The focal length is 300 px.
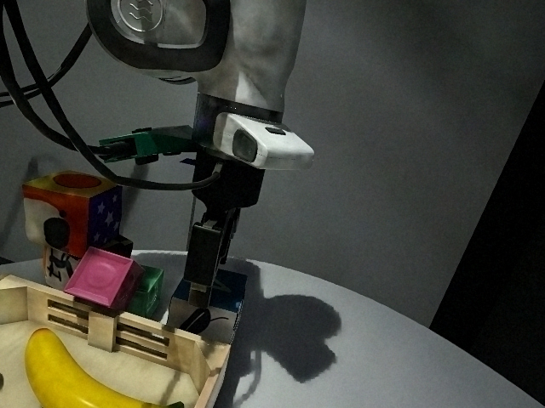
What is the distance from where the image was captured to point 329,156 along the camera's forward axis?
3.375 ft

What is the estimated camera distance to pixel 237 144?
0.261 meters

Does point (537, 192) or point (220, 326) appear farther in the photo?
point (537, 192)

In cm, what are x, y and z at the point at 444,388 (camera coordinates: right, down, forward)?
(23.3, 25.1, 41.0)

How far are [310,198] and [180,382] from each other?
0.821 metres

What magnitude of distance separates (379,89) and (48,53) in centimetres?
122.3

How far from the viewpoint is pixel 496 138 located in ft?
2.978

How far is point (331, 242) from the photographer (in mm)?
1111

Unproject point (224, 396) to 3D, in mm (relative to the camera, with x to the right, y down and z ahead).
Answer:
(-53, 211, 329)

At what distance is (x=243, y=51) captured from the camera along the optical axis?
0.826 feet

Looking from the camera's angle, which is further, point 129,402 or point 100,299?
point 100,299

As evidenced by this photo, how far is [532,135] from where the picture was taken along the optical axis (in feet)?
2.917

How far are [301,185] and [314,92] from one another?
1.037 ft

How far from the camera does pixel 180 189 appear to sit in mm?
215

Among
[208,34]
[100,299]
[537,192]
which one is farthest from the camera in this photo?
[537,192]

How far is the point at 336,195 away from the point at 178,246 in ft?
2.245

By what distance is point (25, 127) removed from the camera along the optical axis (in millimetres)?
1265
